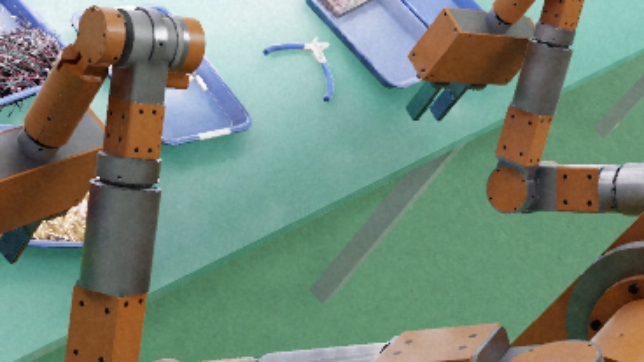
Q1. Tell me the distance between the camera and the blue tray at 373,32.
A1. ~2.14 m

Q2. Along the viewing direction, how far away is the blue-handled pliers at 314,49?
A2. ~2.02 m

Q3. In this picture, how far from the camera is point 399,191?
A3. ~2.67 m

Q4. Depth-wise, which is further back, point 216,116 or point 403,194?
A4. Point 403,194

Q5. At what distance from the camera does point 427,79 appear?
A5. ~1.79 m

Q6. Is point 602,275 less than 0.5 m from the camera? Write 1 for yes and 0 for no.
A6. 0

Q7. How far back from the lens is point 573,6?
A7. ~1.74 m

Q8. What's the camera's distance to point 508,163?
A8. ~1.81 m

